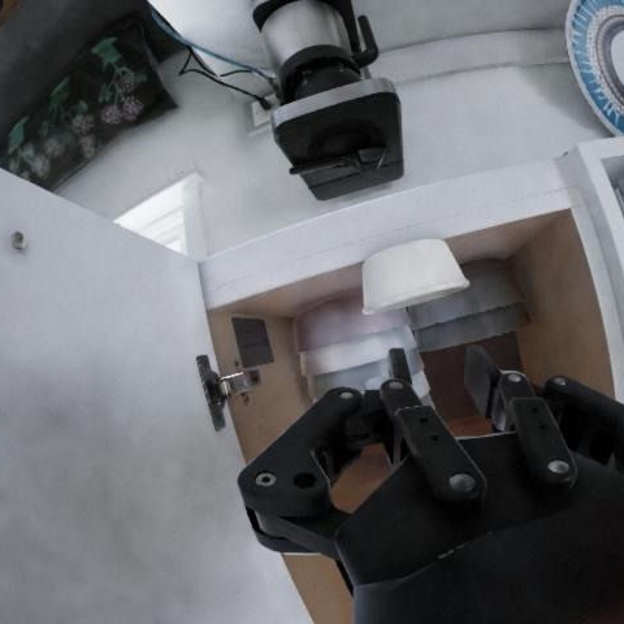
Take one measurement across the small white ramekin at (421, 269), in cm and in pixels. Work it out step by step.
Physical size: about 7.7 cm
Edge pixels: (362, 287), (456, 260)
Size in the image = sqrt((456 - 362)^2 + (287 - 260)^2) = 98 px
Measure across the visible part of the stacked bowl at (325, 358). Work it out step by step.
Physical size: about 15.7 cm
Edge pixels: (301, 366), (414, 337)
Size in the image = sqrt((414 - 301)^2 + (366 - 337)^2) = 117 px
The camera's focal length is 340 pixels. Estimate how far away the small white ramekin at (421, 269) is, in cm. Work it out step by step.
Distance = focal length * physical size / size in the image = 340 * 7.7 / 98 = 26.7 cm
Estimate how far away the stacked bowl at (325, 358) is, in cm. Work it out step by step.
Distance = focal length * physical size / size in the image = 340 * 15.7 / 117 = 45.6 cm
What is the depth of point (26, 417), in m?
0.087
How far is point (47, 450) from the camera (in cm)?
9.3
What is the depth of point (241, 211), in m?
0.695
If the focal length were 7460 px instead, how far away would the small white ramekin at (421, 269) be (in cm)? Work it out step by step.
Distance = focal length * physical size / size in the image = 7460 * 7.7 / 98 = 586.1 cm
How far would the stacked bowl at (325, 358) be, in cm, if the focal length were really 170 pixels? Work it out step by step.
Distance = focal length * physical size / size in the image = 170 * 15.7 / 117 = 22.8 cm
